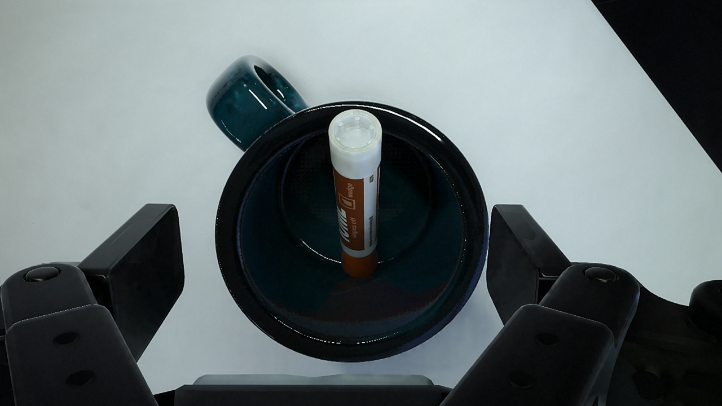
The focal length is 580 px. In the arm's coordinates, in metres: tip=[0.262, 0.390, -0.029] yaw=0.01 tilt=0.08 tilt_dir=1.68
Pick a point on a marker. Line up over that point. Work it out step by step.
Marker: pixel (359, 211)
Where the gripper would land: (345, 179)
Gap right in the picture ≈ 0.005 m
Gap up in the picture ≈ -0.016 m
Picture right, in the arm's axes = (cos(yaw), sin(yaw)) = (cos(0.01), sin(0.01)) = (1.000, 0.010)
Picture up, in the arm's axes = (-sin(yaw), cos(yaw)) = (-0.010, 1.000)
Move = gap right × picture right + gap up × picture up = 0.005 × (1.000, 0.010) + (-0.016) × (-0.010, 1.000) = (0.005, -0.016) m
Goal = tip + move = (0.262, 0.390) + (0.005, -0.016) = (0.267, 0.374) m
Length of the move = √(0.005² + (-0.016)²) = 0.017 m
Lined up to begin with (within 0.02 m)? 0.017 < 0.02, so yes
